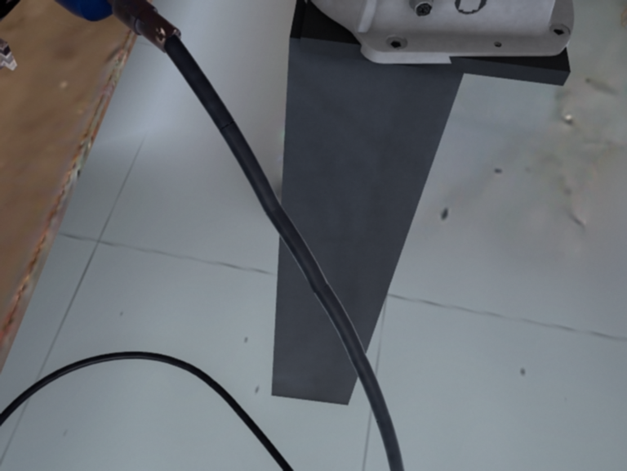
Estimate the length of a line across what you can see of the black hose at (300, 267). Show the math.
Real size ≈ 40.2 cm
Edges: (176, 35), (400, 452)
Apparent size = √((400 - 176)² + (452 - 35)²) = 473 px
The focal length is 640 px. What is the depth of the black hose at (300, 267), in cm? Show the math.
Distance from the camera = focal length · real size / apparent size = 640 · 40.2 / 473 = 54.4 cm
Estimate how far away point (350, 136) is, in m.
0.583
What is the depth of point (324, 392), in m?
1.124
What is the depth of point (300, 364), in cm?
103.0
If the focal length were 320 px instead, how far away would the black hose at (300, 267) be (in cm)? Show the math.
Distance from the camera = focal length · real size / apparent size = 320 · 40.2 / 473 = 27.2 cm
